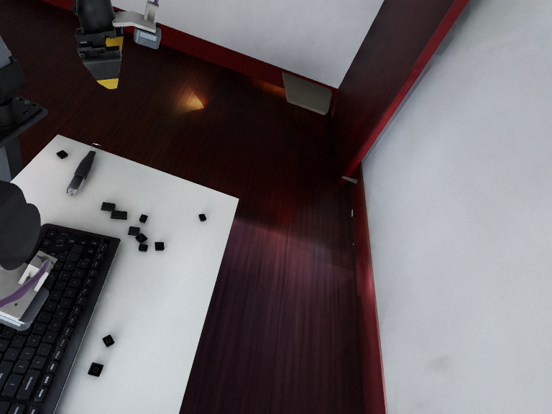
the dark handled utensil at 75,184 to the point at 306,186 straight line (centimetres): 159
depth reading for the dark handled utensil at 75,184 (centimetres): 74
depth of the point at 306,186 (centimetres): 222
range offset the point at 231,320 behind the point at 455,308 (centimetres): 29
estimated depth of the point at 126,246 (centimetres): 71
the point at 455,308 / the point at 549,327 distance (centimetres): 30
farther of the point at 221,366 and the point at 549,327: point at 221,366
